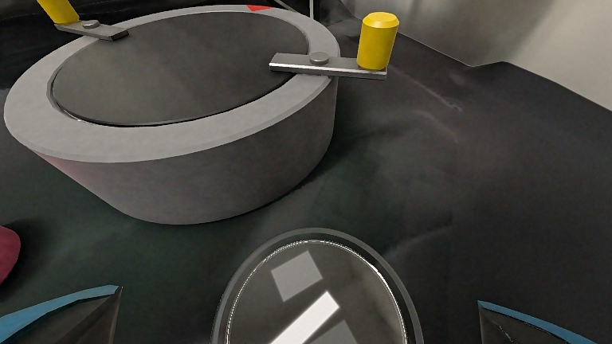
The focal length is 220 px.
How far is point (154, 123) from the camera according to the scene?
10.8 cm

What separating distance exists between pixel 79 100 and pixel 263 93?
0.336ft

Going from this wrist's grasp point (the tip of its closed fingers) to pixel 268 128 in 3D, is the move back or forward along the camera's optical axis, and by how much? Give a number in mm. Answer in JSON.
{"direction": "forward", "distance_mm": 21}

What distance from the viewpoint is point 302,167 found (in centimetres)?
15.2

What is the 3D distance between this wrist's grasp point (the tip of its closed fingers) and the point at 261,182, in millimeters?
74

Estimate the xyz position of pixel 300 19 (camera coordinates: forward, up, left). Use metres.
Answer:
(0.194, 0.135, 0.005)

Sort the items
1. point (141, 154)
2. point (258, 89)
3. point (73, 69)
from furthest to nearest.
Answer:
1. point (73, 69)
2. point (258, 89)
3. point (141, 154)

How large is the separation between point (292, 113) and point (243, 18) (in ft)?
0.483

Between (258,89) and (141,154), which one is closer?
(141,154)

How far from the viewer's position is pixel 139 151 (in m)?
0.095

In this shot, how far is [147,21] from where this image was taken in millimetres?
199

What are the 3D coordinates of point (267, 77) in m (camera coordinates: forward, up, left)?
(0.132, 0.057, 0.023)

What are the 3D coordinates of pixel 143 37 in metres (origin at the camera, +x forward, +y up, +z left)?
(0.176, 0.108, 0.130)

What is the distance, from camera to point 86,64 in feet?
0.489

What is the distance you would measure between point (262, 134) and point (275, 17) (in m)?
0.151

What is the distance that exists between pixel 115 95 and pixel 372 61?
5.69 inches

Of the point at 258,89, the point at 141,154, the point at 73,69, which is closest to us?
the point at 141,154

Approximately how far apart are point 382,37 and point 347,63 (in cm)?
2.6

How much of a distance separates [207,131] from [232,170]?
2.3 centimetres

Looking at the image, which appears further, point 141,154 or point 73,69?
point 73,69

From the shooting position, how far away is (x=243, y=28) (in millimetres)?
184

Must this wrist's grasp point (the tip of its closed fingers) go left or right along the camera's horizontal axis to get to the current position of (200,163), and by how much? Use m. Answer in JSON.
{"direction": "left", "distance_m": 0.049}

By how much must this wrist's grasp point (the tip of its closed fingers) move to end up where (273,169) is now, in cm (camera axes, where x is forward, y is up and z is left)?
(4.4, 6.0, 1.8)

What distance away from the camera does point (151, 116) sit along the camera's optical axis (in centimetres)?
11.1

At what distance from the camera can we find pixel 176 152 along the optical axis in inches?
3.78

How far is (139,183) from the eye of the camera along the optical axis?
0.107 meters

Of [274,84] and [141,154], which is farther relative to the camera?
[274,84]
